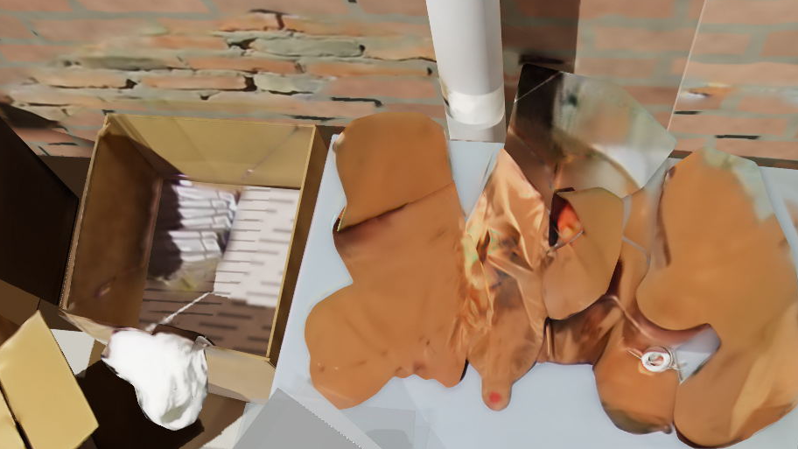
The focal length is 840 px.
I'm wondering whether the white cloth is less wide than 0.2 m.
Yes.
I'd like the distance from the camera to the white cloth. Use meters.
Around 1.43 m.
